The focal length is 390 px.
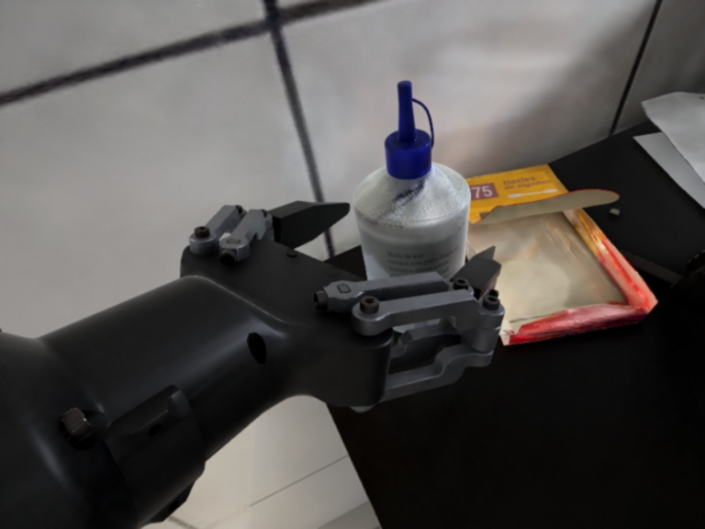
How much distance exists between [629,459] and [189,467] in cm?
19.8

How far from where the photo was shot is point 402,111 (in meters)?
0.17

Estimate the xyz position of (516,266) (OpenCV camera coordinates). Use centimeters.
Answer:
(11.5, 0.2, 27.4)

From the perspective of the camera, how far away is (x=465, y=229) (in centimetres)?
20.1

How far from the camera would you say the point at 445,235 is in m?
0.19

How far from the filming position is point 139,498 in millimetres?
80

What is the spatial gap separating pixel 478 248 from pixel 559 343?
8.9cm

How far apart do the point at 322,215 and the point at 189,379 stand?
0.14 meters

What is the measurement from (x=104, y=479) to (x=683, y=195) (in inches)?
15.16

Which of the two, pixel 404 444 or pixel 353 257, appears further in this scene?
pixel 353 257

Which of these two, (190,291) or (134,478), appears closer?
(134,478)

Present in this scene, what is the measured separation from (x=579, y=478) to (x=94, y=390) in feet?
0.67

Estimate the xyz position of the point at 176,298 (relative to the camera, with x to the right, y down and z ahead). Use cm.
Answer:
(-4.6, 0.9, 10.2)

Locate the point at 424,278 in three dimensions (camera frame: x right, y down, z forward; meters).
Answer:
(0.024, 0.005, 0.132)

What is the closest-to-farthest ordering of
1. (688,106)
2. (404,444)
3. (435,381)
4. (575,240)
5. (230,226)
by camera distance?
(435,381), (230,226), (404,444), (575,240), (688,106)

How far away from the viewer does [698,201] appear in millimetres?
286

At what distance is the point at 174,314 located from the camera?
0.10 m

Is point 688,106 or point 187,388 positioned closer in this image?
point 187,388

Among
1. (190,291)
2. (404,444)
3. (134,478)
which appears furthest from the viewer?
(404,444)

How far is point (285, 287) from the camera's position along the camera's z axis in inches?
5.26

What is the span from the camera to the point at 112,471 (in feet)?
0.24

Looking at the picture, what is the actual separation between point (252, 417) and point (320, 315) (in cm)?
3.5

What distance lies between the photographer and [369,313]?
0.11m
